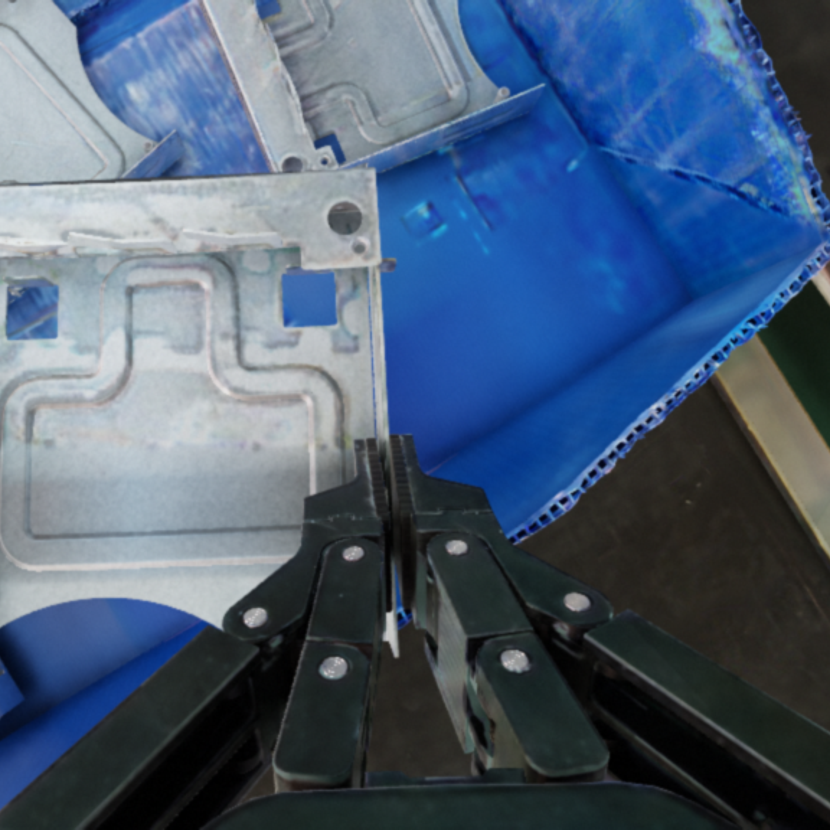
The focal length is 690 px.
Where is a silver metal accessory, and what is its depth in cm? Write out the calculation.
Position in the image: (56, 467)
Opposite edges: (138, 178), (153, 601)
Size in the image = √((153 − 138)² + (601 − 178)²) = 423 px
Physical size ≈ 10.3 cm
Distance = focal length × physical size / size in the image = 690 × 10.3 / 423 = 16.8 cm
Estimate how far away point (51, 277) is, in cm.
18.5
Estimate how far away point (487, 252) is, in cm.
29.3
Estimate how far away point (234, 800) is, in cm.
9.9
